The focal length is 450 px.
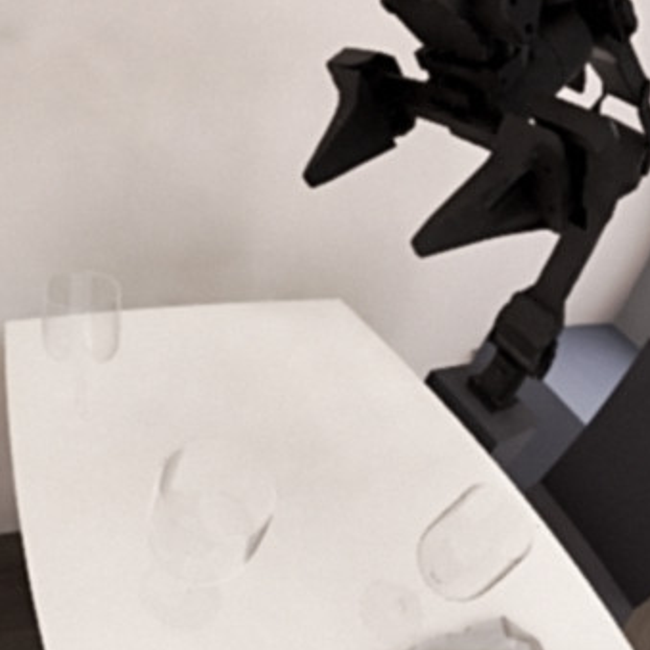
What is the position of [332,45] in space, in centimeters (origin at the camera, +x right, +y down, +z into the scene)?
(3.7, -43.4, 60.8)

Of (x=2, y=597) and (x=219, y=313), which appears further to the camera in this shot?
(x=2, y=597)

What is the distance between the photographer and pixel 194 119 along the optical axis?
562 millimetres

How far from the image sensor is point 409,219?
36.34 inches

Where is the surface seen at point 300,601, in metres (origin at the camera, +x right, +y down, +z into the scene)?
(-0.009, 0.189, 0.267)

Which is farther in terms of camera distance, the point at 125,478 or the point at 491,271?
the point at 491,271

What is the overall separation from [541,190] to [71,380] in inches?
15.35

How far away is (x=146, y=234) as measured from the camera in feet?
2.027

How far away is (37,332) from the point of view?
1.292 ft

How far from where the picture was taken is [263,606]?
254 mm

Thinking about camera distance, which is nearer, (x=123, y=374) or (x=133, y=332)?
(x=123, y=374)

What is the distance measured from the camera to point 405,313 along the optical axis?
1109 millimetres

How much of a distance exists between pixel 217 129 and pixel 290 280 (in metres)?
0.327

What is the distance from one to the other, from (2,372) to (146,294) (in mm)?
278

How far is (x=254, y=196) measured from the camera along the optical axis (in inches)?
27.12

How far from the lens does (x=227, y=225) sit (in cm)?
69.1

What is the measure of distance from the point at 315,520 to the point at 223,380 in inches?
6.82
